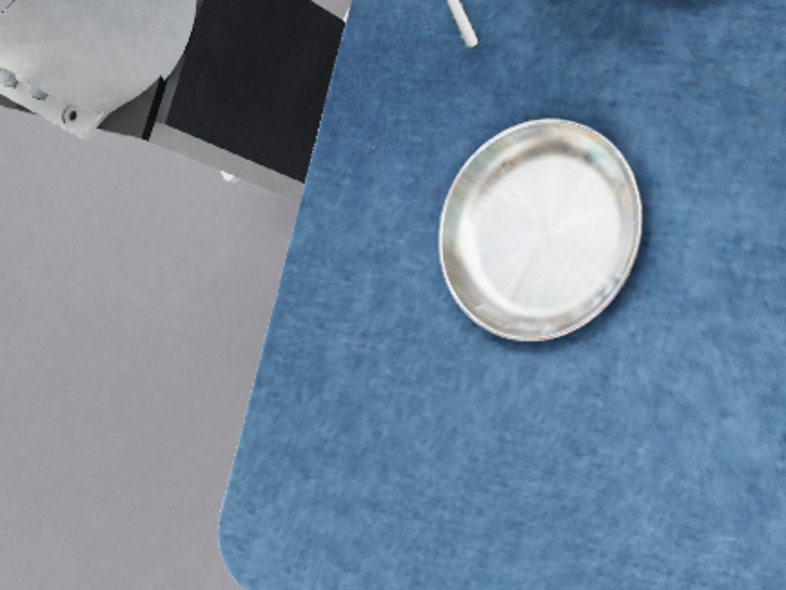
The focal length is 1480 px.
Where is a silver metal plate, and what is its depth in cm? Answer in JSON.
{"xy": [532, 220], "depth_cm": 92.5}
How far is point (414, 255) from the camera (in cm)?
96.0
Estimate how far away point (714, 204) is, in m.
0.873
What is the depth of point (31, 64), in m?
1.029
